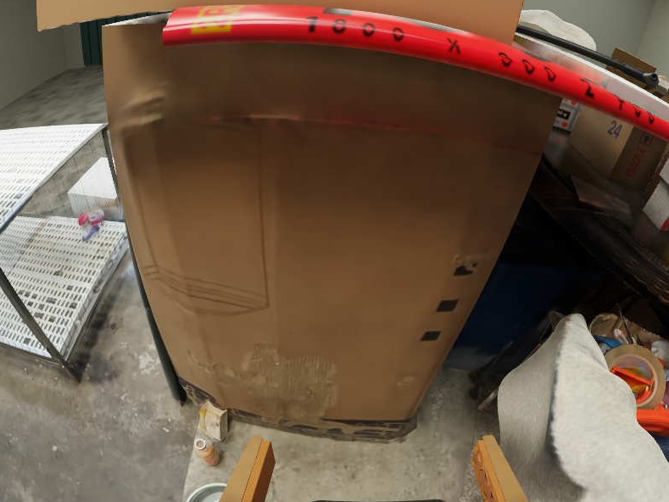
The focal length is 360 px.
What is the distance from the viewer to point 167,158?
0.39 meters

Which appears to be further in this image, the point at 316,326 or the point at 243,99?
the point at 316,326

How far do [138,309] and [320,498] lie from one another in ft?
3.07

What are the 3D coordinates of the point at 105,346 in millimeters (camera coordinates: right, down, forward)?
(-829, 335, 1102)

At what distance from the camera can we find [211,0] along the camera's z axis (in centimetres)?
19.4

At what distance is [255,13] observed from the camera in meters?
0.18

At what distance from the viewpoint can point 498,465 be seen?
95mm

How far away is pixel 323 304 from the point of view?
1.769 feet

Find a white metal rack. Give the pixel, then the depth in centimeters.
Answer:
(19, 304), 70.3 centimeters

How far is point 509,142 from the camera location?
1.126 ft

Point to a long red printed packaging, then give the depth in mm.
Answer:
(196, 30), 175 mm

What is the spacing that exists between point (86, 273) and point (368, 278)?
1165mm

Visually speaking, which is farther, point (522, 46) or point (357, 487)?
point (357, 487)

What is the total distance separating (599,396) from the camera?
27.4 cm

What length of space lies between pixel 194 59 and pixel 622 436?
0.54 meters

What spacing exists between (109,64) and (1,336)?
3.658 feet

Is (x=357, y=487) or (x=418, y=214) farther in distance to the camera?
(x=357, y=487)

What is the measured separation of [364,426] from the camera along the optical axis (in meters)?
0.81

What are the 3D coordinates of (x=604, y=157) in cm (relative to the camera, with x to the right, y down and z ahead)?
(61.8, -22.2, 65.8)
